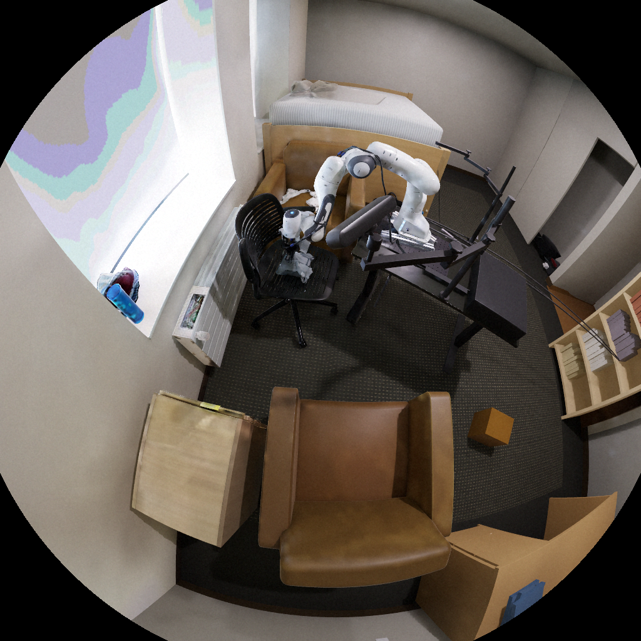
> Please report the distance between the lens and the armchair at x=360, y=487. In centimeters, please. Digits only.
95.0
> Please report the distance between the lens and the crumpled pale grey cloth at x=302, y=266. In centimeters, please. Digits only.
138.1
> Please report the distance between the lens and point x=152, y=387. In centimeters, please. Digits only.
92.4
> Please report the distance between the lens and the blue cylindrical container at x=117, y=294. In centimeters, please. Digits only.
72.8
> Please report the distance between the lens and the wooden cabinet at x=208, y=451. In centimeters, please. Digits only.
73.6
